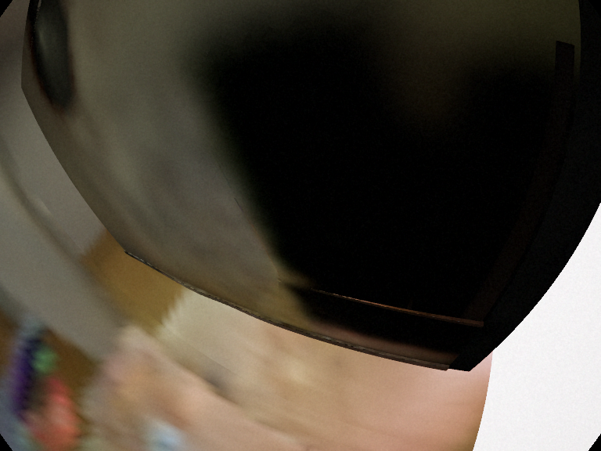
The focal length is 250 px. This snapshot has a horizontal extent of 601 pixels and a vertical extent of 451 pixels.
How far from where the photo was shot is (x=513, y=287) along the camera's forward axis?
55.2 cm

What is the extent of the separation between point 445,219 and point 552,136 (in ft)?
1.047

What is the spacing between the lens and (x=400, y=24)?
0.979 feet

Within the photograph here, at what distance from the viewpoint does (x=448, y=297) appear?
2.367ft

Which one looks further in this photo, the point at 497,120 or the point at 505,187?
the point at 505,187

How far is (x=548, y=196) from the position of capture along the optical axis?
34.8cm

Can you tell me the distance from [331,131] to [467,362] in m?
1.348

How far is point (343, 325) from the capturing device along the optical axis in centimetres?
123.6

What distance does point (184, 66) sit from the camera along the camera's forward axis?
527 millimetres

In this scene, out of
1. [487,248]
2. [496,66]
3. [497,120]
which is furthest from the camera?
[487,248]

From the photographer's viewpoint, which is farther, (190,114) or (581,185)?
(190,114)

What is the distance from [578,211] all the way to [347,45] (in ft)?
2.025

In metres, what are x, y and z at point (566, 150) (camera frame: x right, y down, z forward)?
(0.506, -0.142, 0.270)

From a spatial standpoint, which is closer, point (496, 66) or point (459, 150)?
point (496, 66)

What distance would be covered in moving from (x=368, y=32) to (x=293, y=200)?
0.490 metres

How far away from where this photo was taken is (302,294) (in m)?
1.166

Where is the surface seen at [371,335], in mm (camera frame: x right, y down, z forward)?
(368, 571, 1190)

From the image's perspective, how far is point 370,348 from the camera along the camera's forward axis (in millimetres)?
1334

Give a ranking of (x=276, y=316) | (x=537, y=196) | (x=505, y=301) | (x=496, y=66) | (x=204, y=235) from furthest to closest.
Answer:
(x=276, y=316) > (x=204, y=235) > (x=505, y=301) > (x=537, y=196) > (x=496, y=66)

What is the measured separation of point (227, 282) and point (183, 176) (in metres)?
0.857

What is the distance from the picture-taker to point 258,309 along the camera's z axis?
66.09 inches

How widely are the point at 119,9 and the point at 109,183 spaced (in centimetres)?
133.8

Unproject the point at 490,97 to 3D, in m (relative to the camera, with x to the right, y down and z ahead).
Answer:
(0.327, -0.221, 0.308)
